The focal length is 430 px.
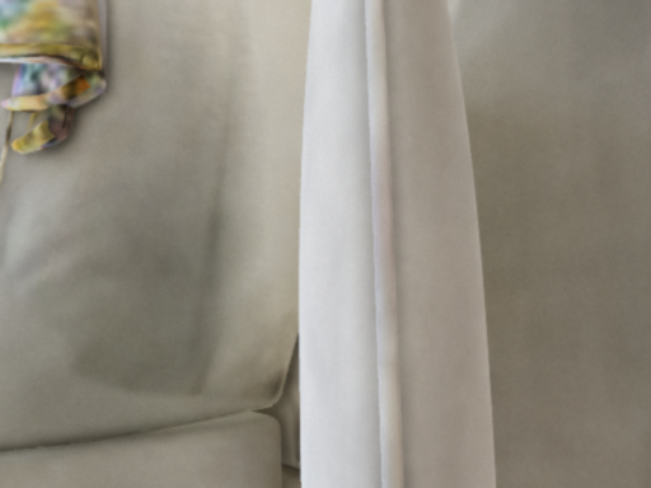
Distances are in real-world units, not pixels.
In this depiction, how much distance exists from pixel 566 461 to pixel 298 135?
0.43 meters

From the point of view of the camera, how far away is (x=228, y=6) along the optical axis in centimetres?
48.2

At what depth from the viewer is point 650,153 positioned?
340 mm

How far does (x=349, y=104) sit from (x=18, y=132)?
0.44m

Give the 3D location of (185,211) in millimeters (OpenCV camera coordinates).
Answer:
(-150, -35, 461)

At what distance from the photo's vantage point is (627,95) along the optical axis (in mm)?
356

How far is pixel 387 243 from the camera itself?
13.5 centimetres

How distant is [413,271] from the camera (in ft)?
0.45

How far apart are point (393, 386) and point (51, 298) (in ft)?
1.37

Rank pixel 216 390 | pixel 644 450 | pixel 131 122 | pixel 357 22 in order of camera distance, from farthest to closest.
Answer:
1. pixel 216 390
2. pixel 131 122
3. pixel 644 450
4. pixel 357 22

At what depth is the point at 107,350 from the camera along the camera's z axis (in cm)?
44.5

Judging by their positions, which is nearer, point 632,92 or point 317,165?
point 317,165

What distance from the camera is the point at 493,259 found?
17.34 inches

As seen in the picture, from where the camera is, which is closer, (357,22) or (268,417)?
(357,22)

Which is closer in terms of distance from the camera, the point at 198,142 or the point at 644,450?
the point at 644,450

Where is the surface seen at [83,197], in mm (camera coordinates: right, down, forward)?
(-244, -47, 436)

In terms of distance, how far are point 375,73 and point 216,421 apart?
0.54 metres

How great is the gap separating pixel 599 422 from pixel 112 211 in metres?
0.49

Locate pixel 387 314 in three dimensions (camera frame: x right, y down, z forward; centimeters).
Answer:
(1.9, 2.1, 13.1)

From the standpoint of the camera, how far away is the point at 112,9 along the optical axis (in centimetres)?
45.1

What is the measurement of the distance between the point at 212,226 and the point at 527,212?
1.068 feet

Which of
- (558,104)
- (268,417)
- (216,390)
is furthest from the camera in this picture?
(268,417)

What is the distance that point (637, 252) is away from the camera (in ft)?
1.15
